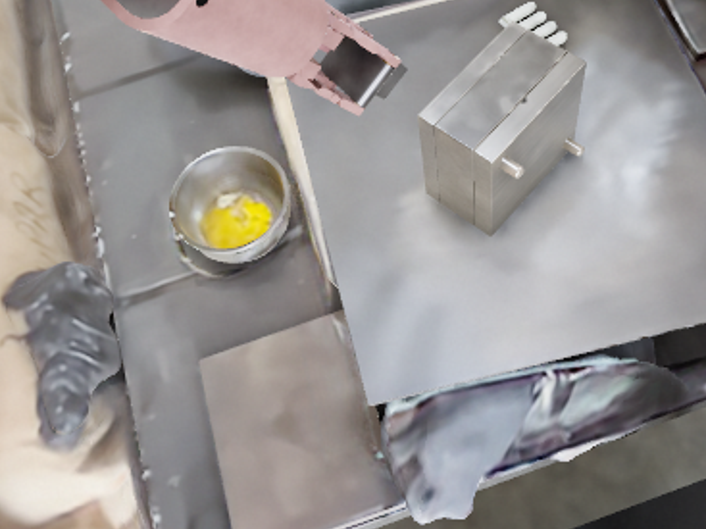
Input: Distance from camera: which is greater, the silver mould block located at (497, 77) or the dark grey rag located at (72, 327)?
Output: the dark grey rag
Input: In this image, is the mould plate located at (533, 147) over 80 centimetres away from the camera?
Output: no
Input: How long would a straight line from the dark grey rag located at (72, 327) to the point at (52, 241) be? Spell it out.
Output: eleven centimetres
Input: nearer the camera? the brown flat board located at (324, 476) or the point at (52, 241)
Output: the brown flat board located at (324, 476)
